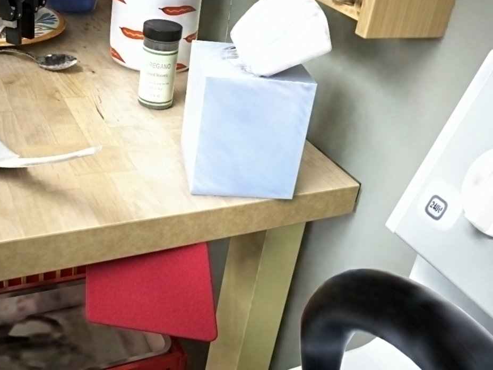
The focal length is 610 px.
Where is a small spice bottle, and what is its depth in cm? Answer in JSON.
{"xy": [161, 57], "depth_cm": 77.4}
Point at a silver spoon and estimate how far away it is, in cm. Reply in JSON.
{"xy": [57, 59], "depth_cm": 89.8}
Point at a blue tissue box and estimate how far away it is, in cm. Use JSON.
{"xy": [264, 89], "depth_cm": 58.9}
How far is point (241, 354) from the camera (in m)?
0.877
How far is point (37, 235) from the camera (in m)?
0.545
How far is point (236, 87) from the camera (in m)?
0.585
